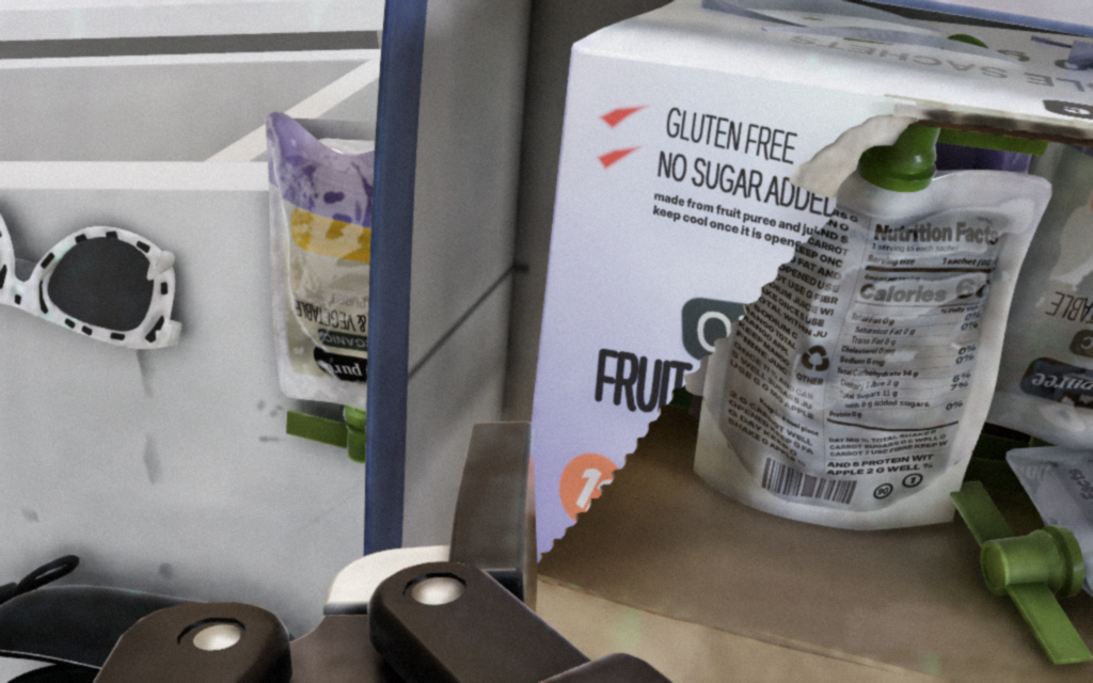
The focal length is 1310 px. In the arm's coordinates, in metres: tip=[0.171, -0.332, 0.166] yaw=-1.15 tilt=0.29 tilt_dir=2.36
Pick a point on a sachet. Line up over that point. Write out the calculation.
Sachet: pixel (1007, 558)
Where the gripper would land: (900, 116)
Error right in the picture: about 0.035 m
Error up in the picture: about -0.114 m
Picture right, in the arm's axes = (cos(yaw), sin(yaw)) = (cos(-1.15), sin(-1.15)) = (0.408, -0.913)
Picture up, in the arm's axes = (-sin(yaw), cos(yaw)) = (0.913, 0.408)
Move = error right * picture right + error up * picture up = 0.035 * (0.408, -0.913) + (-0.114) * (0.913, 0.408) = (-0.090, -0.078) m
Goal = tip + move = (0.171, -0.332) + (-0.090, -0.078) = (0.081, -0.410) m
Length of the move = sqrt((-0.090)^2 + (-0.078)^2) = 0.119 m
Already lined up (within 0.02 m)? 0.119 >= 0.02, so no
